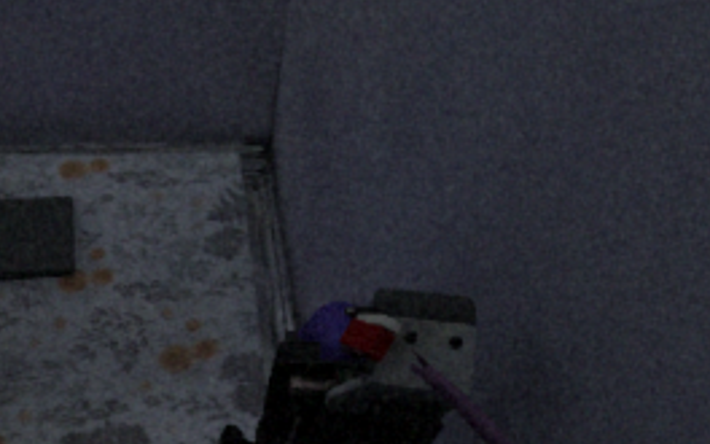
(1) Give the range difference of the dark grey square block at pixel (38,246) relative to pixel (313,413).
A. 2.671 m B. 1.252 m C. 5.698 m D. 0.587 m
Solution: D. 0.587 m
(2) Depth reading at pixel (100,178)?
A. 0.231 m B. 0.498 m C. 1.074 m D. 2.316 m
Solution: C. 1.074 m
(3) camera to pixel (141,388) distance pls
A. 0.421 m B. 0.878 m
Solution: B. 0.878 m
